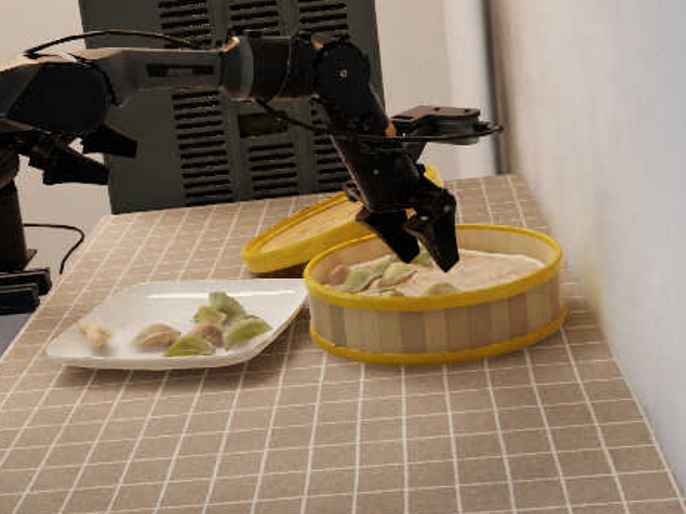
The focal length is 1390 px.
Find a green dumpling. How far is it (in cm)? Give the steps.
Location: (242, 334)
Opposite edges: (222, 339), (262, 320)
Span in pixels = sqrt((262 - 222)**2 + (339 - 320)**2) = 44 px
True span ~ 4.8 cm
Depth = focal length * true span / span in pixels = 1390 * 4.8 / 44 = 151.6 cm
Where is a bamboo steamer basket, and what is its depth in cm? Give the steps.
Location: (541, 313)
Opposite edges: (309, 310), (561, 281)
Span in pixels = sqrt((561 - 309)**2 + (310 - 281)**2) = 254 px
True span ~ 25.3 cm
Depth = focal length * true span / span in pixels = 1390 * 25.3 / 254 = 138.5 cm
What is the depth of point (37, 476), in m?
1.19
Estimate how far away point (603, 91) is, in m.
1.22
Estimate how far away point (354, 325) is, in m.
1.36
